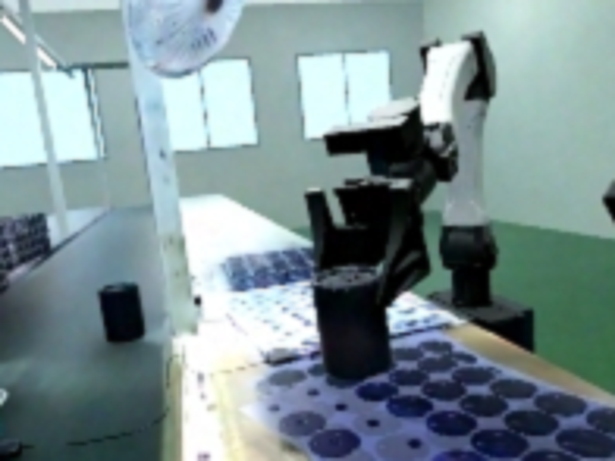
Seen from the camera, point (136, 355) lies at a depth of 0.882 meters.
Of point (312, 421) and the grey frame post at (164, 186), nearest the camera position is point (312, 421).
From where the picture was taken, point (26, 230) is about 1.904 meters away.
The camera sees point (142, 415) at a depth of 0.661 meters.
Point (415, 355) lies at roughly 0.677 meters from the camera.
